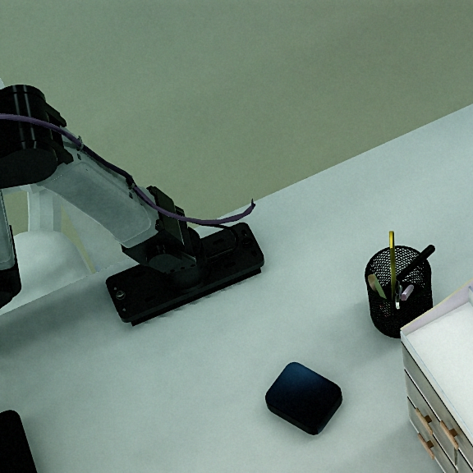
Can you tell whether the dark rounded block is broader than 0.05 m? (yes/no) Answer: yes
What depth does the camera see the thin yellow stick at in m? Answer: 1.9 m
